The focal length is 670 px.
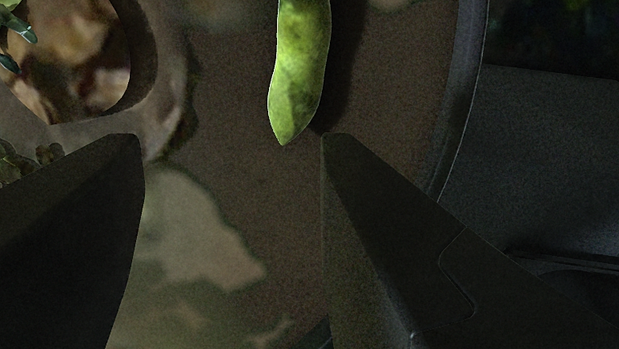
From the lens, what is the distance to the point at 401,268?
0.06 meters

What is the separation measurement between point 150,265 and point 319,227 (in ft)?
0.15

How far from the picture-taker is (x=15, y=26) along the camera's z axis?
136 millimetres

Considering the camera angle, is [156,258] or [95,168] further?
[156,258]

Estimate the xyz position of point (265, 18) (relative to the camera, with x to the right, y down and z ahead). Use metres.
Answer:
(-0.010, -0.034, 0.142)

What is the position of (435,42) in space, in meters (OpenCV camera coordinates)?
(0.027, -0.028, 0.141)

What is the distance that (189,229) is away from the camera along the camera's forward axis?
0.539 feet

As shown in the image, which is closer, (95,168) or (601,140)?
(95,168)

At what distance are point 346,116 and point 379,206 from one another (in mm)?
82

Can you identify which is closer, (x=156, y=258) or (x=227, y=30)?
(x=227, y=30)

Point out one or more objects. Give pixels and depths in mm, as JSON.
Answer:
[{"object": "green pod", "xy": [314, 10], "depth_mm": 131}, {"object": "brown leaf", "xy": [81, 26], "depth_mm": 138}]

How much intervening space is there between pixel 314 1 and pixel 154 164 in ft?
0.19

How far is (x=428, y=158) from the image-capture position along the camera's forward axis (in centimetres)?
14.9

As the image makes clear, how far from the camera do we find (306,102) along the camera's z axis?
0.459 feet

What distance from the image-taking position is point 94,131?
15.6 centimetres

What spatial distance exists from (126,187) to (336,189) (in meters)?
0.03

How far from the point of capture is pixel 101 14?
0.456 ft

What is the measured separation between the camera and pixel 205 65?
148mm
